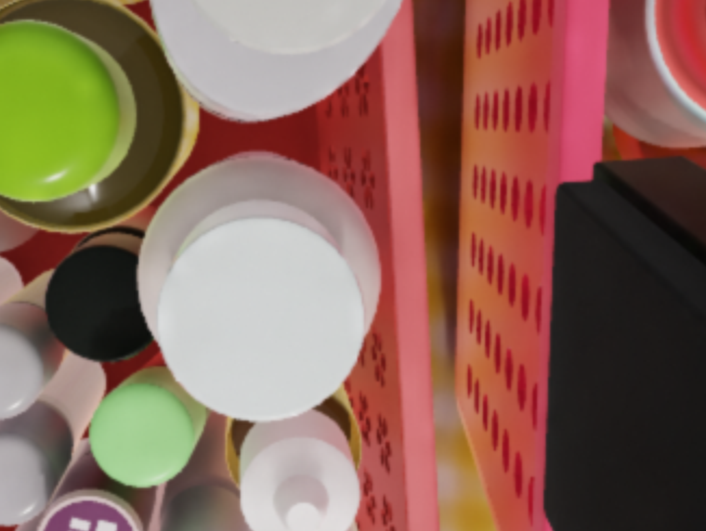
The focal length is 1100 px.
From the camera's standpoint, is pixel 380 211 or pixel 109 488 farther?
pixel 380 211

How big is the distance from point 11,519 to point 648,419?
6.55 inches

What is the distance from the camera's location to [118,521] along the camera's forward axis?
0.189m

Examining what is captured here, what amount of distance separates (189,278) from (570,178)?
5.0 cm

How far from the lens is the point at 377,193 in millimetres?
217

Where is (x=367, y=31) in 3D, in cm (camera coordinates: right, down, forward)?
(0.2, -2.8, 13.4)

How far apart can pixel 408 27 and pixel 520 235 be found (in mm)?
44

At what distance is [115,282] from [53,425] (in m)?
0.038

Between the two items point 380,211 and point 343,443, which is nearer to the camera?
point 343,443

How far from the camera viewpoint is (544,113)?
0.175 metres

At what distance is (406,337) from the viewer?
211mm

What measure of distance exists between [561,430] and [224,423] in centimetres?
19.8

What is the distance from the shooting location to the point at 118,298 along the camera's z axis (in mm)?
198

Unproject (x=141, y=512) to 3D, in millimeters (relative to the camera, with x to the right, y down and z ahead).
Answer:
(-38, 45, 196)

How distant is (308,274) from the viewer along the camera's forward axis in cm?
13.3

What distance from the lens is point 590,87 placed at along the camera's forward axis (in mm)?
142

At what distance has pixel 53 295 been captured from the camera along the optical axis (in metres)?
0.197

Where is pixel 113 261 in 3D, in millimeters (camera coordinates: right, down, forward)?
(-43, -1, 197)

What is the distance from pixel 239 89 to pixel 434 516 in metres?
0.113

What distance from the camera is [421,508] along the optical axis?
0.706ft
